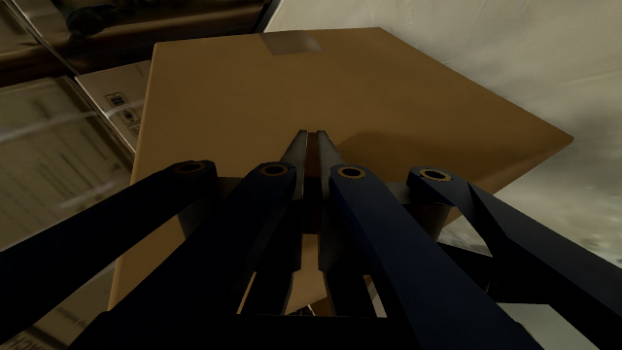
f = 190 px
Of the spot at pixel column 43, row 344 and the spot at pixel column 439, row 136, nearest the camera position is the spot at pixel column 439, row 136.
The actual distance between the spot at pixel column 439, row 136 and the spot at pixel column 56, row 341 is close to 147 centimetres.
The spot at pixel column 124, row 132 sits 84 centimetres from the camera.
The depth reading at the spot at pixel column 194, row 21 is 99 centimetres.
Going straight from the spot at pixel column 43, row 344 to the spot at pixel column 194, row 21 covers 156 centimetres.
